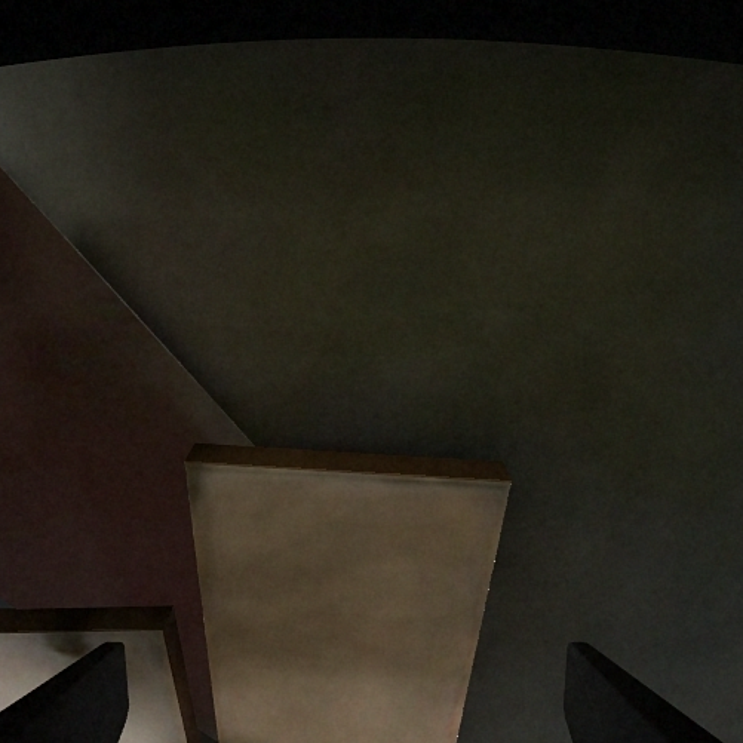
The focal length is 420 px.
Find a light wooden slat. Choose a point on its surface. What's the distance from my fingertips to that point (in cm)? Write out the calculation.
Where the fingertips would meet: pixel (346, 673), depth ≈ 7.1 cm
Light wooden slat: pixel (404, 588), depth ≈ 7.8 cm
Forward = object depth - fingertip depth = 7.8 - 7.1 = 0.7 cm
Right of the fingertips ≈ 1.0 cm
Down from the fingertips ≈ -1.0 cm
Distance = √(forward² + right² + down²) = √(0.7² + 1.0² + (-1.0)²) = 1.6 cm
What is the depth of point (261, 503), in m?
0.071
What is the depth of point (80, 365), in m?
0.068
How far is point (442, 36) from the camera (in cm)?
1.5
